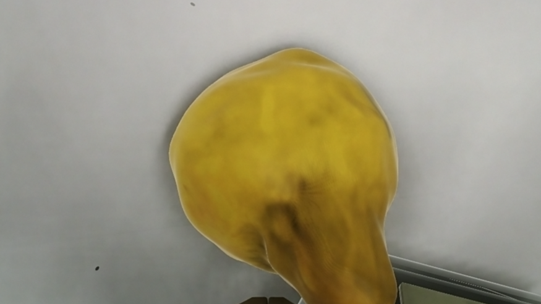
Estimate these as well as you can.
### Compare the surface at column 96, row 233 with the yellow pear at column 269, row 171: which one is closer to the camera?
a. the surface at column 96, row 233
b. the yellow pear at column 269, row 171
b

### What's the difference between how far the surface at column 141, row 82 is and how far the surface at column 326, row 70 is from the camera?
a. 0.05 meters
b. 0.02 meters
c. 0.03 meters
c

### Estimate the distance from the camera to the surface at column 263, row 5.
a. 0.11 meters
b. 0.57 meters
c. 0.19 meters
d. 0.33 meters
c

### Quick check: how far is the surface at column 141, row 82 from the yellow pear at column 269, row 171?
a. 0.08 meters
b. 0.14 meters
a

